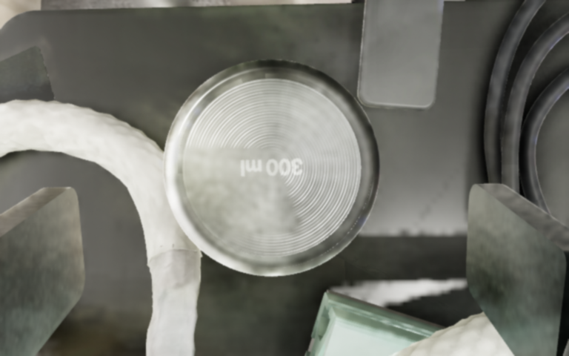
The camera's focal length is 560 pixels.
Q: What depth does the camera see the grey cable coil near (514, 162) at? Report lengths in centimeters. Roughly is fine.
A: 20 centimeters.
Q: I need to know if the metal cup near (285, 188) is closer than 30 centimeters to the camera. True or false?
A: True.
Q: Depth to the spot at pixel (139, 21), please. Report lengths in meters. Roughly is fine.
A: 0.21 meters.
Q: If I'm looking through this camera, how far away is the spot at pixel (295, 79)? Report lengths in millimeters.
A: 145 millimeters.
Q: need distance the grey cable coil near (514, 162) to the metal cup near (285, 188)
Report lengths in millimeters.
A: 101 millimeters.
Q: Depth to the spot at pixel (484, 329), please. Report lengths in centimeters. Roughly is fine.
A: 15 centimeters.
